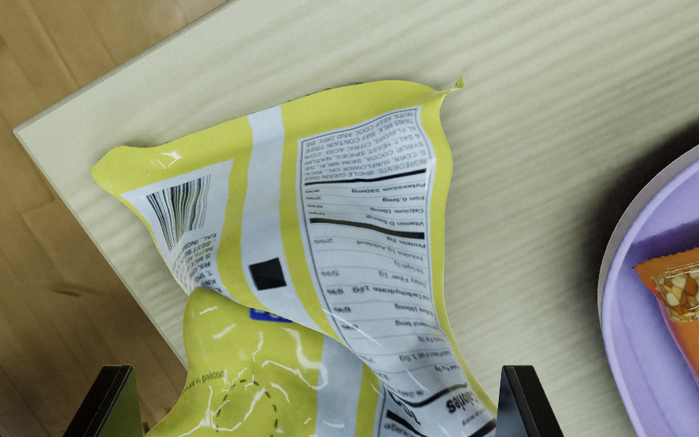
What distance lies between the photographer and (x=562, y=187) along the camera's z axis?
0.259 meters

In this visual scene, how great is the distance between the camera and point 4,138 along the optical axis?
3.238 ft

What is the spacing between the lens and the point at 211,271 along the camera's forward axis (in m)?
0.202

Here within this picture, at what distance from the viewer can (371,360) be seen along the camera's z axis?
7.59 inches

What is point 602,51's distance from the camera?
0.242 meters

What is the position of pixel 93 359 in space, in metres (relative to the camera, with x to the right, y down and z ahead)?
(-0.399, 0.219, 1.118)

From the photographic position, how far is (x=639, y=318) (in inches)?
10.80

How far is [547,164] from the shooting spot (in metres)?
0.256

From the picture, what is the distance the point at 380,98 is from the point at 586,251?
0.327 ft

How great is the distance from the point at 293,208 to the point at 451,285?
0.296 feet

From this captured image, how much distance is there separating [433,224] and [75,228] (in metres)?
0.917

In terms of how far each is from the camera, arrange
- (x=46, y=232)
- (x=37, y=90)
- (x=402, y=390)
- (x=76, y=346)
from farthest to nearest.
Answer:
1. (x=76, y=346)
2. (x=46, y=232)
3. (x=37, y=90)
4. (x=402, y=390)

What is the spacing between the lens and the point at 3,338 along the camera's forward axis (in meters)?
1.105

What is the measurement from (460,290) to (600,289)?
0.052 metres

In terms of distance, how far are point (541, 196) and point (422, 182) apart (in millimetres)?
62

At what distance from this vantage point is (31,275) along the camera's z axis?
1.065 m

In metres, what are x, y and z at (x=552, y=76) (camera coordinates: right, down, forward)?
(0.069, -0.048, 0.245)

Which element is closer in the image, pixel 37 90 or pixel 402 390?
pixel 402 390

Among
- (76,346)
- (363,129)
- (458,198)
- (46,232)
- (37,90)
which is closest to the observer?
(363,129)

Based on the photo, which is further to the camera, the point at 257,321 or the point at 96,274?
the point at 96,274

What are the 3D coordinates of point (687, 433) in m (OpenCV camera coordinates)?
(0.138, 0.088, 0.294)

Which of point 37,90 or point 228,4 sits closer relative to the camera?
point 228,4

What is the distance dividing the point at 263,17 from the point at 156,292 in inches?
4.38
